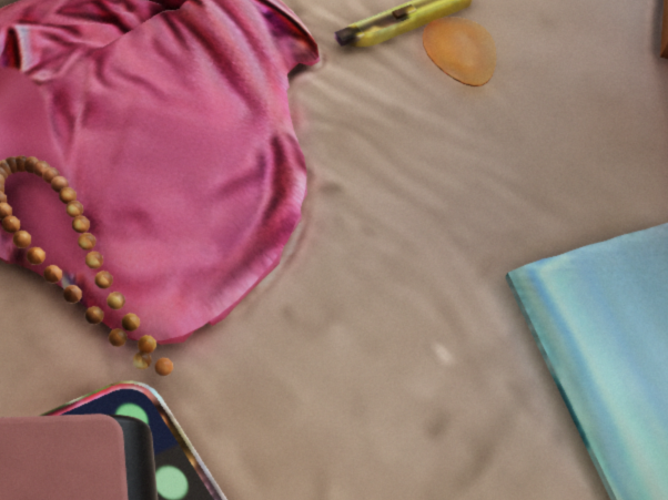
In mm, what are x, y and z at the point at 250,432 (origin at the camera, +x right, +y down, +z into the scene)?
(-36, 79, 341)

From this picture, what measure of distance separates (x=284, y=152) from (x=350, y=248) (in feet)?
0.204

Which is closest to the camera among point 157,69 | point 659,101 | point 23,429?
point 23,429

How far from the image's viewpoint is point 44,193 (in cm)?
36.9

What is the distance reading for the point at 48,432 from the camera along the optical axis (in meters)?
0.092

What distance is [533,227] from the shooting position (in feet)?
1.368

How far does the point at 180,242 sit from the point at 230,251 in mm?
24

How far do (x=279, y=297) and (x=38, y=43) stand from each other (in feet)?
0.622

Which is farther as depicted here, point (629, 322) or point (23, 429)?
point (629, 322)

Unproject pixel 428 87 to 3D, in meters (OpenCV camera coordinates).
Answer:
(0.056, -0.096, 0.461)

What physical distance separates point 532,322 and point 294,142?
0.503 ft

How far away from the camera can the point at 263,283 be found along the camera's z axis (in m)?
0.380

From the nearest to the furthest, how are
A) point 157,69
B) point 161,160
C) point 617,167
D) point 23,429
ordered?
point 23,429 → point 161,160 → point 157,69 → point 617,167

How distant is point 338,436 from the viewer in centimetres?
34.5

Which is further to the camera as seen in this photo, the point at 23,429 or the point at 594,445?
the point at 594,445

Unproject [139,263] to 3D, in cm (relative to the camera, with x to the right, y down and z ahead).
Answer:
(-8.9, 0.6, 35.8)

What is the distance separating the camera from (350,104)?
447mm

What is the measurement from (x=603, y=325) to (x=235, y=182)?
192 mm

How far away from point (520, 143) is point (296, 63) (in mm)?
136

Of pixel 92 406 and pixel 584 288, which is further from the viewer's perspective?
pixel 584 288

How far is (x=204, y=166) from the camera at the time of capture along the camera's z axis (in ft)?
1.269

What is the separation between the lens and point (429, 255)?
1.312 ft

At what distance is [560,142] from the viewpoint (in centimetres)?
45.1
